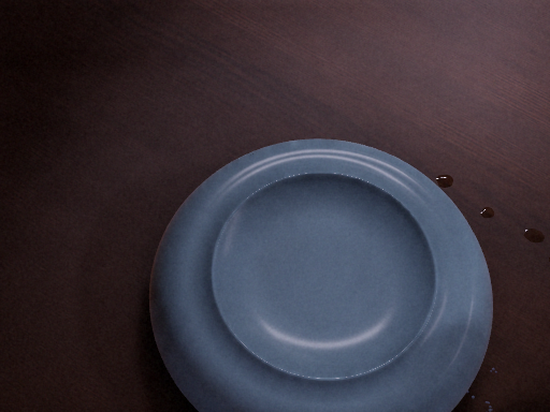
I'd like the distance from the camera to the surface at <290, 268>. -> 0.457 m.
quick q: the surface at <120, 72> under 0.87 m from the cam? Return a boolean. -> True
Between the surface at <102, 117> and the surface at <303, 405>, which is further from where the shot was taken? -> The surface at <102, 117>.
Figure out whether the surface at <374, 373> or the surface at <518, 235> is nearer the camera. -> The surface at <374, 373>.
Range to the surface at <237, 245>? -> 0.463 m.
The surface at <102, 117> to the surface at <290, 268>, how far? -> 0.174 m.
